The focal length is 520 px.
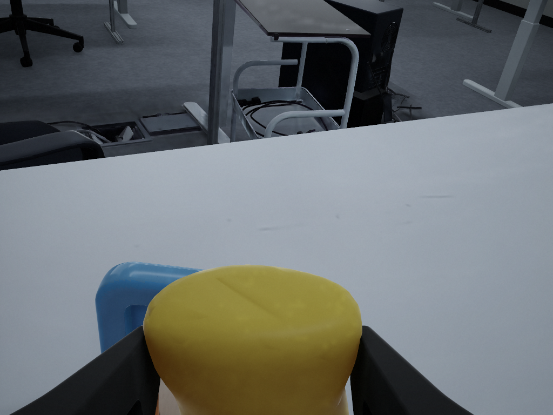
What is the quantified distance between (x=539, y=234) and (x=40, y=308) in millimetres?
395

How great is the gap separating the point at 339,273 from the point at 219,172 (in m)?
0.161

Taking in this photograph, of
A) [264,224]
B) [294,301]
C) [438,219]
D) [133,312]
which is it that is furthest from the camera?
[438,219]

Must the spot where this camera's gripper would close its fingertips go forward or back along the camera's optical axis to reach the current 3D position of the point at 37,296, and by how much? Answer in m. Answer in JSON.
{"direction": "forward", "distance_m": 0.214}

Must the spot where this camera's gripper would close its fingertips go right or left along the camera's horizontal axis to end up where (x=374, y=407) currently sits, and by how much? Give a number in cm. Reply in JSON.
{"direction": "right", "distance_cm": 2.0}

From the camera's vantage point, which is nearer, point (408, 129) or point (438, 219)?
point (438, 219)

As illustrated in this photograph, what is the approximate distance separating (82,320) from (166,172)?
18.1 cm

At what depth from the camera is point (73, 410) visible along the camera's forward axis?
0.067 metres

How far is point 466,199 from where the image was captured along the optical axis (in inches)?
18.93

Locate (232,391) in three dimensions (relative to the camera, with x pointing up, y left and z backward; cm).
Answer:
(-3.2, 0.8, -9.0)

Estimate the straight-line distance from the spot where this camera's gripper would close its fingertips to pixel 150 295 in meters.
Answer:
0.112

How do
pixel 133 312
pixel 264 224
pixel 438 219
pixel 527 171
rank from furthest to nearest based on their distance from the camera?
pixel 527 171 > pixel 438 219 > pixel 264 224 > pixel 133 312

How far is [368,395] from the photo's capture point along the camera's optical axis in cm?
8.8

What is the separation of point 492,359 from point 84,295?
0.850ft

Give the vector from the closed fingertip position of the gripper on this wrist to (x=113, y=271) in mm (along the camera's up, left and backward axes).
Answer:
(3, 63, -107)

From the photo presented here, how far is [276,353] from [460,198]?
0.430 metres

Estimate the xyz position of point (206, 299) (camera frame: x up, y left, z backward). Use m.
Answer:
(-0.017, 0.013, -0.094)

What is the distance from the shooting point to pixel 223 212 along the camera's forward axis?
1.374 ft

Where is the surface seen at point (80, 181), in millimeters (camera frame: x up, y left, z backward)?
(22, 165, -432)

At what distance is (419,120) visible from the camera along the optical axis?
2.047 ft

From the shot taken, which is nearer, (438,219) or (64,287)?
(64,287)

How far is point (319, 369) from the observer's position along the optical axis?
91 millimetres

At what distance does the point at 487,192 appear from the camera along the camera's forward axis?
49.6 cm

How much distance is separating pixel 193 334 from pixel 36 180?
0.387 m

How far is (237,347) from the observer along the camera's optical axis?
87 mm

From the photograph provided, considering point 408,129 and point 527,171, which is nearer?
point 527,171

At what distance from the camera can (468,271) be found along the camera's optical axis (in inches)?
15.40
